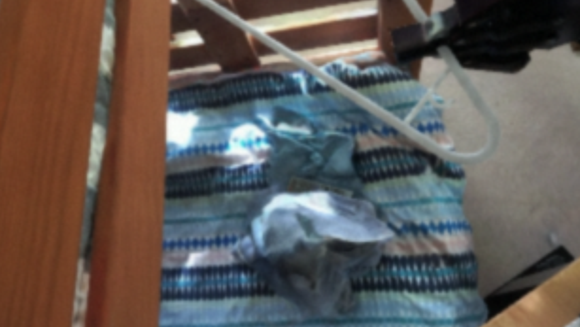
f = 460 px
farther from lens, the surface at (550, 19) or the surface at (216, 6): The surface at (216, 6)
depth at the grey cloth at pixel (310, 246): 1.1 m
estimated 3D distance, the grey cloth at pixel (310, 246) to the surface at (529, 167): 1.2 m
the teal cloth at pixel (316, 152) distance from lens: 1.4 m
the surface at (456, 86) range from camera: 2.0 m
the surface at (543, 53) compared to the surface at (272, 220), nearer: The surface at (272, 220)
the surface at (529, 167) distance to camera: 1.9 m
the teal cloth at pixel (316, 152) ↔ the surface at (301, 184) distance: 0.1 m
